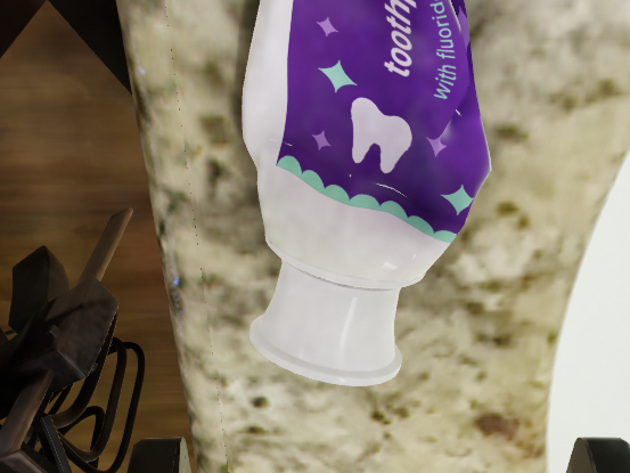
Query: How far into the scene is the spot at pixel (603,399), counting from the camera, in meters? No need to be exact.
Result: 0.33 meters
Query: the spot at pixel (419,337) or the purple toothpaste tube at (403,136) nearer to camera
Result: The purple toothpaste tube at (403,136)
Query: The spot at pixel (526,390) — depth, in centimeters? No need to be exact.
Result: 21 centimeters
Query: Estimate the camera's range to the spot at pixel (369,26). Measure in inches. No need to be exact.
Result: 5 inches
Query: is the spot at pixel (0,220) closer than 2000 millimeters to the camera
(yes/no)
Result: Yes
